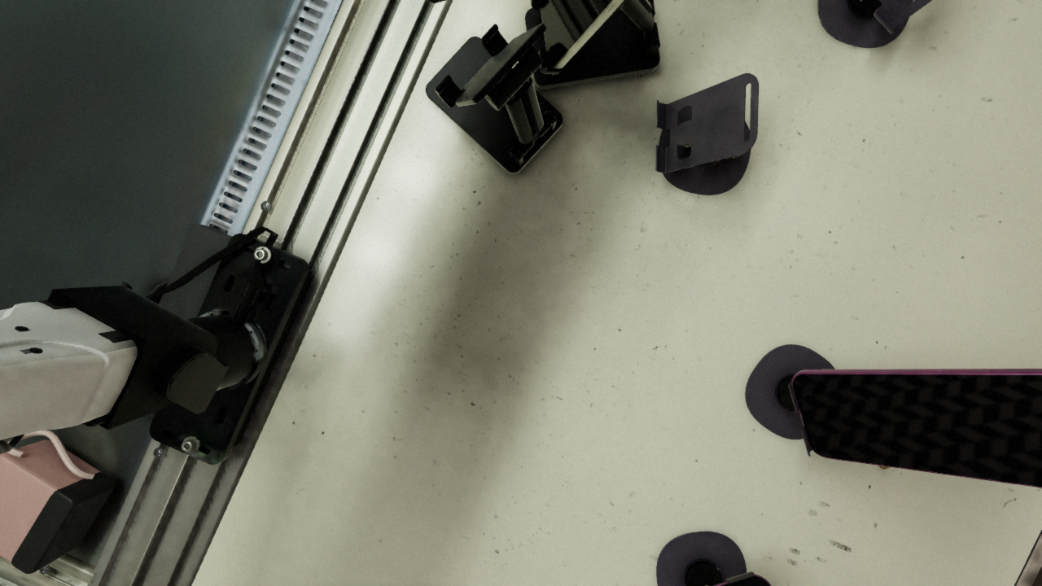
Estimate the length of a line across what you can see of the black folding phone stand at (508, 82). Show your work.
Actual span ≈ 11.4 cm
Edges: (465, 42), (558, 129)
Span in pixels = √((558 − 465)² + (129 − 42)²) = 127 px
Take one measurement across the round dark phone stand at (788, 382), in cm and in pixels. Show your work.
Actual span ≈ 8.5 cm
Edges: (774, 433), (799, 345)
Span in pixels = √((799 − 774)² + (433 − 345)²) = 91 px
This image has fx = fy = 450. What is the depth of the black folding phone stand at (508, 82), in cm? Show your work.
Distance from the camera = focal length × actual span ÷ span in pixels = 450 × 11.4 ÷ 127 = 40.4 cm
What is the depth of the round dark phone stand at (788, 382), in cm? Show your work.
Distance from the camera = focal length × actual span ÷ span in pixels = 450 × 8.5 ÷ 91 = 42.0 cm
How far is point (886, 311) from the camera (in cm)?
41.6
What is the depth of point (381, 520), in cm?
42.6
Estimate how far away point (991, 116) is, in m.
0.411
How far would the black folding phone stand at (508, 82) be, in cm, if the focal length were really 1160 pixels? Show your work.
Distance from the camera = focal length × actual span ÷ span in pixels = 1160 × 11.4 ÷ 127 = 104.1 cm
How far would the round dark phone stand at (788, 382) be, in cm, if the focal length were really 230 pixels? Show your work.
Distance from the camera = focal length × actual span ÷ span in pixels = 230 × 8.5 ÷ 91 = 21.5 cm
